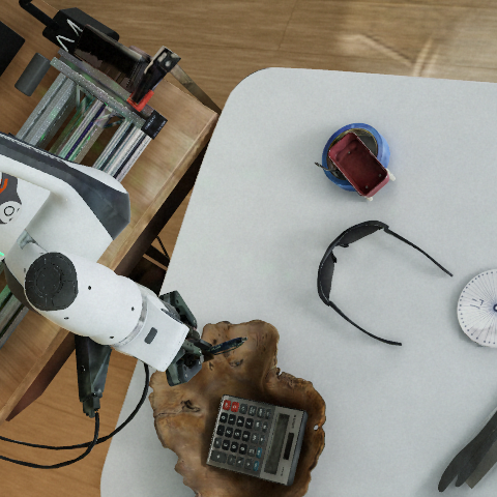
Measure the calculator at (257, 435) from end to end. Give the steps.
True size ≈ 10.2 cm
Edges: (248, 476), (266, 402)
Size in pixels = √((266 - 248)² + (476 - 402)²) = 76 px
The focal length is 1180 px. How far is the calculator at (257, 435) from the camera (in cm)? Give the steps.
Depth = focal length × true size / size in pixels = 1180 × 10.2 / 76 = 158.4 cm
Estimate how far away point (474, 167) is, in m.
1.598
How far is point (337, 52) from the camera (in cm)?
268.0
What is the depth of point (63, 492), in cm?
266.8
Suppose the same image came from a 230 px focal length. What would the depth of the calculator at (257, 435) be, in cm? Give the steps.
Depth = focal length × true size / size in pixels = 230 × 10.2 / 76 = 30.9 cm
